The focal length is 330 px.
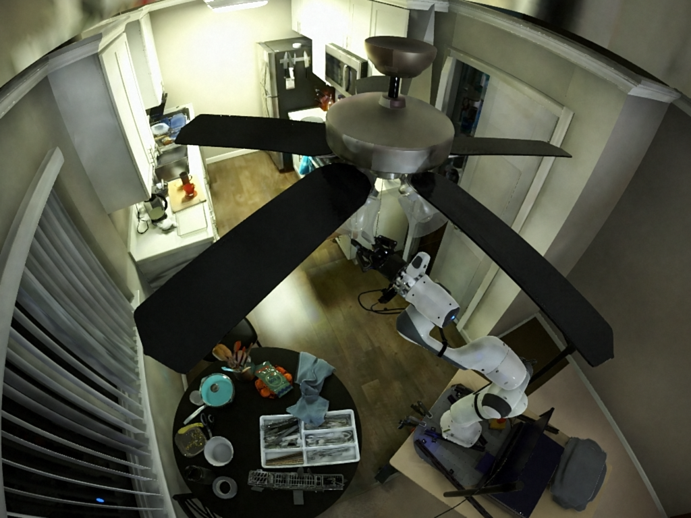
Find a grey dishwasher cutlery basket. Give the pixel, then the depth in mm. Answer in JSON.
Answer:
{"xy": [269, 487], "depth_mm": 1208}

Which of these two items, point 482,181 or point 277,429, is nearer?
point 277,429

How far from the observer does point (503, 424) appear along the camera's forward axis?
4.680ft

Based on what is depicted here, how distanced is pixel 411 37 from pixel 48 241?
2335 mm

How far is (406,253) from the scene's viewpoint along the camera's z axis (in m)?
2.747

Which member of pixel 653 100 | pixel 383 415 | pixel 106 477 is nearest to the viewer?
pixel 106 477

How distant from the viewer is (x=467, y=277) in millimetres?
2601

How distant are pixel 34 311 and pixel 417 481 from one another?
1.786m

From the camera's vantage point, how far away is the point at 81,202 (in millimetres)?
1396

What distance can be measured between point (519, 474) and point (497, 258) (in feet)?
3.467

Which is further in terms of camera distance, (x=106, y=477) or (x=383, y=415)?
(x=383, y=415)

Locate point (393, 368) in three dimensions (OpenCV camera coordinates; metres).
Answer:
(0.395, 0.897, 2.616)

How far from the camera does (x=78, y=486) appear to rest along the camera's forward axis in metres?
0.760

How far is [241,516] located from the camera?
127.2cm

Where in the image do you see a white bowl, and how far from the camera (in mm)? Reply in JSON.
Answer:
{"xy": [220, 447], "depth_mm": 1505}

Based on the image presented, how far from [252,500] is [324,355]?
143.9 cm

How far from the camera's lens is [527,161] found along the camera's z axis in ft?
5.514

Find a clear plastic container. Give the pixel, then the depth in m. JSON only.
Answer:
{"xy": [186, 447], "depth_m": 1.467}

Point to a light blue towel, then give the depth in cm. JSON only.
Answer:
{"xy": [309, 364], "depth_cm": 186.5}

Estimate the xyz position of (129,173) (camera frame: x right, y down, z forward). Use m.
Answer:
(-1.298, -0.514, 1.678)

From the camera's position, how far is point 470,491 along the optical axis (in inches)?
39.25

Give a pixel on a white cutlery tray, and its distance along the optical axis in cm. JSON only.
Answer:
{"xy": [328, 460], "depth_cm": 150.8}

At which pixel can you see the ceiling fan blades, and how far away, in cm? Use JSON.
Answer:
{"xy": [223, 267], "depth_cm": 53.1}
